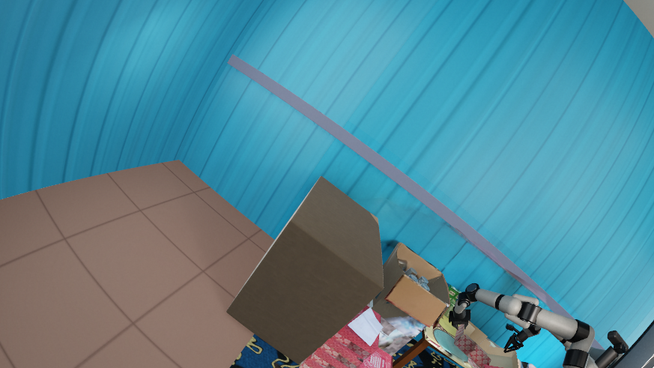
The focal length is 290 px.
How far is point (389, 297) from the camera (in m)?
1.065
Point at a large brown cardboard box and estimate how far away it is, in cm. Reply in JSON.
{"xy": [321, 267], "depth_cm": 83.0}
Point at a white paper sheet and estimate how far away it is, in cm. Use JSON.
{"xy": [373, 327], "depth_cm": 95.2}
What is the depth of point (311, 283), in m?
0.851
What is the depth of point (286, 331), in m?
0.922
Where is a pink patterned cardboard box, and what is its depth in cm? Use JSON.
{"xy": [487, 364], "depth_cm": 108.6}
